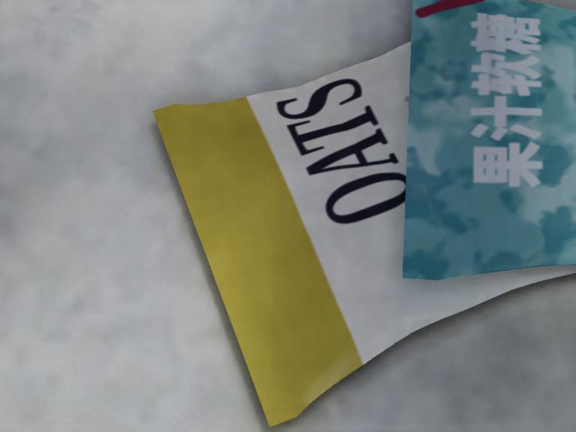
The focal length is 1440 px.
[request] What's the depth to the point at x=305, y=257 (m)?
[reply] Close to 0.369 m.
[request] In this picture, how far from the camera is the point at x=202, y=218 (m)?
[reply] The point at x=202, y=218 sits about 0.380 m away.
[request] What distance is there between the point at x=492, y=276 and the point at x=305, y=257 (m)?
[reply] Approximately 0.048 m.
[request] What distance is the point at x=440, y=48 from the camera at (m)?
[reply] It's 0.393 m away.
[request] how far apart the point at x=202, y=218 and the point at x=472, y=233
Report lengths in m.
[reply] Looks like 0.071 m.
